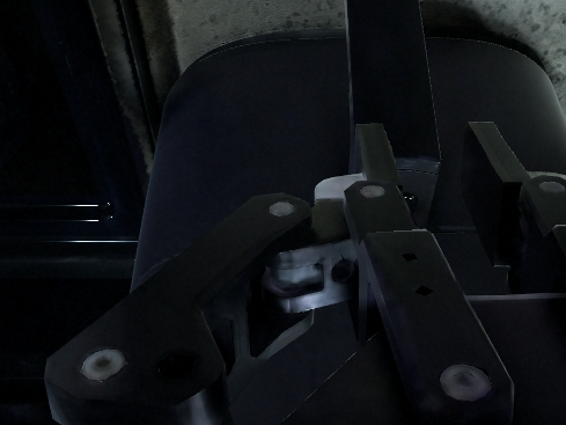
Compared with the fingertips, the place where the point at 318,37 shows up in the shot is higher.
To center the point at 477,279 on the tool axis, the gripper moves 39 mm right and 81 mm down.
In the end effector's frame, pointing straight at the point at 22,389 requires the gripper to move down.
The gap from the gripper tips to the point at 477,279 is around 107 mm.
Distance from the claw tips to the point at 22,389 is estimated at 350 mm.
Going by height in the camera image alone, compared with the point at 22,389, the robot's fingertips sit higher.
